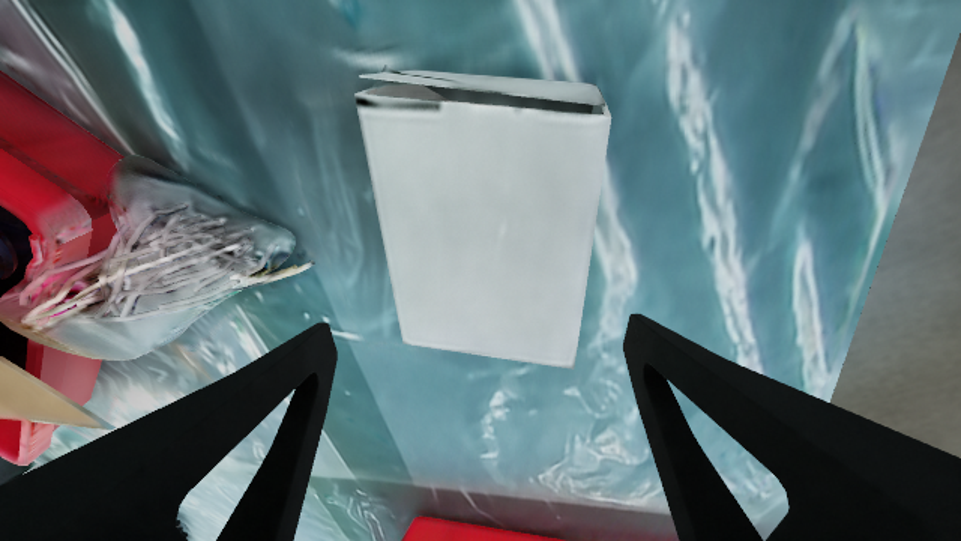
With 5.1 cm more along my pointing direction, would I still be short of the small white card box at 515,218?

no

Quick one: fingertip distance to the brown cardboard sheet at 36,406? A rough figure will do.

32 cm

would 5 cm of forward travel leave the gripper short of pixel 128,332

yes

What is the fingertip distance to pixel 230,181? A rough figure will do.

20 cm

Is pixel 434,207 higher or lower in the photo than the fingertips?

higher

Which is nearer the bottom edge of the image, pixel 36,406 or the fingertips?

pixel 36,406

